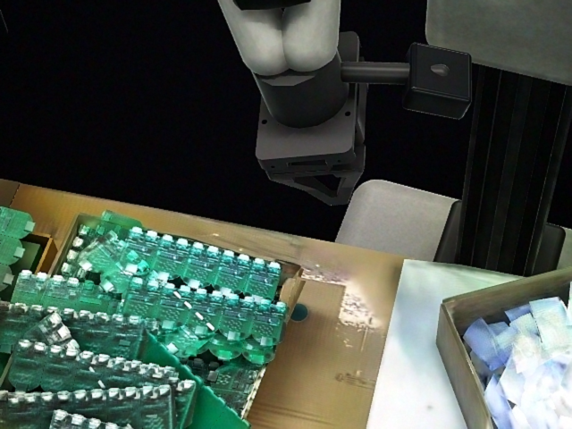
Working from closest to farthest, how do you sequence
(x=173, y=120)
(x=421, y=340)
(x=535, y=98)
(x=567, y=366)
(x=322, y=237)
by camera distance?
(x=567, y=366) → (x=421, y=340) → (x=535, y=98) → (x=322, y=237) → (x=173, y=120)

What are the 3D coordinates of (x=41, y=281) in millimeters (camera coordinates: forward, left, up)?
(1044, 205, -56)

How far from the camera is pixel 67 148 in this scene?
2.142 m

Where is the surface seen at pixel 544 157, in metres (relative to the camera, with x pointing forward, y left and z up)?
(1.361, -0.283, 0.062)

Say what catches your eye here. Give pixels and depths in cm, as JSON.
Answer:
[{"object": "green panel", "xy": [172, 317], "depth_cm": 101.7}]

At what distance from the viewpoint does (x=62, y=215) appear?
3.851 feet

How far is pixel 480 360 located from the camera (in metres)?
1.060

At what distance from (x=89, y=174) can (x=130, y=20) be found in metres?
0.347

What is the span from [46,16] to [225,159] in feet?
1.571

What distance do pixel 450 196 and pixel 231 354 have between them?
1101 mm

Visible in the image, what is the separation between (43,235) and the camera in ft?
3.645

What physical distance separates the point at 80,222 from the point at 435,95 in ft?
1.357

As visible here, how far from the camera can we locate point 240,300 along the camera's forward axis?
3.380 ft

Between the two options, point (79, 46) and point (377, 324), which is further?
point (79, 46)

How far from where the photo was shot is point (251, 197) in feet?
6.793

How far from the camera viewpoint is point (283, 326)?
1019 mm

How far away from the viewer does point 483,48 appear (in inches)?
42.21

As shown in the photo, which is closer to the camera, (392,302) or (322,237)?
(392,302)
